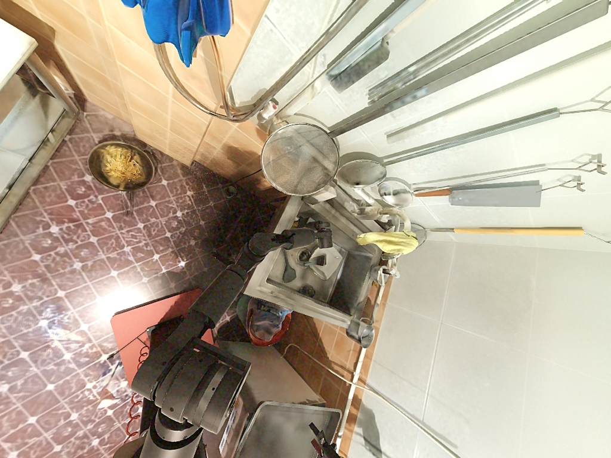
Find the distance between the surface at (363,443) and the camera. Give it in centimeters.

104.1 centimetres

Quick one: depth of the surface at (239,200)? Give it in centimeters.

153.9 centimetres

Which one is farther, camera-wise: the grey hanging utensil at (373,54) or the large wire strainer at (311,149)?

the large wire strainer

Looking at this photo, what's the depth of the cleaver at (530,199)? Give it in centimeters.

58.8 centimetres

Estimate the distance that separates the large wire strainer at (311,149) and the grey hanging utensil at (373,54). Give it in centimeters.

36.2 centimetres

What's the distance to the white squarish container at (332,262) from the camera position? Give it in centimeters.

132.7 centimetres

